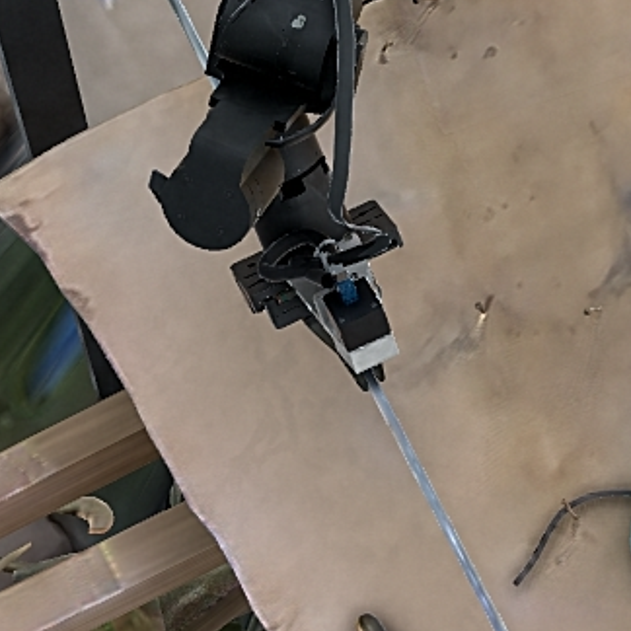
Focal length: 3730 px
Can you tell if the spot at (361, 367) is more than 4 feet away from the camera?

Yep

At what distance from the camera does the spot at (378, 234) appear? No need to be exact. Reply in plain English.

I'd estimate 7 feet.

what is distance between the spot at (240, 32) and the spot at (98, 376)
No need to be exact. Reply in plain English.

I'd say 5 feet.

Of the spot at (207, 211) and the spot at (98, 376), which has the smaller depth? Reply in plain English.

The spot at (207, 211) is nearer.

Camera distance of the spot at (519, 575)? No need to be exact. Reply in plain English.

Close to 8 feet.

